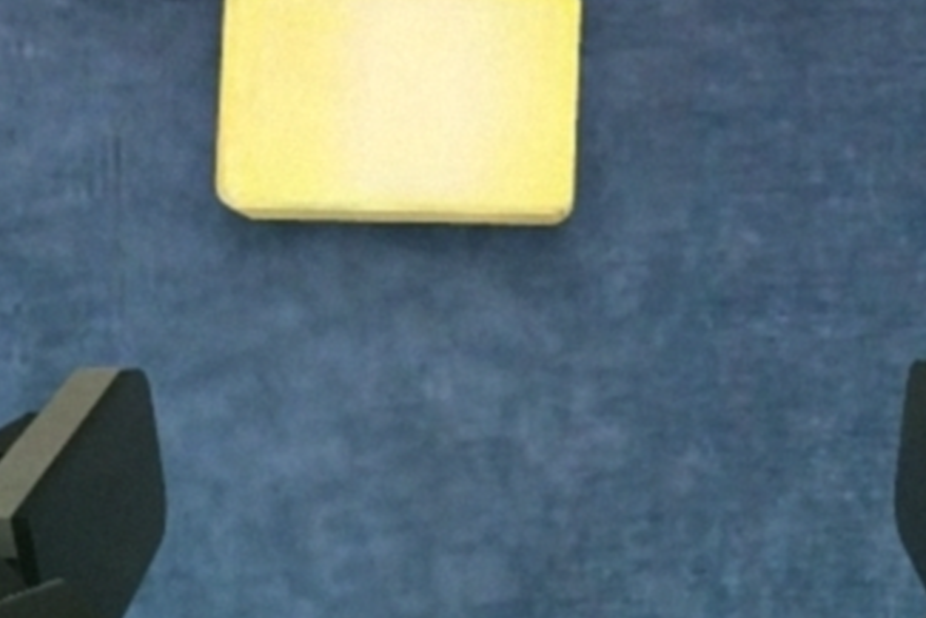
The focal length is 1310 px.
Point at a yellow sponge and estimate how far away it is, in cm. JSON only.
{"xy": [297, 109], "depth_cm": 40.9}
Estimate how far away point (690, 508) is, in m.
0.43
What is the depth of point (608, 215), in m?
0.43
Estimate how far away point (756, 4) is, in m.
0.43
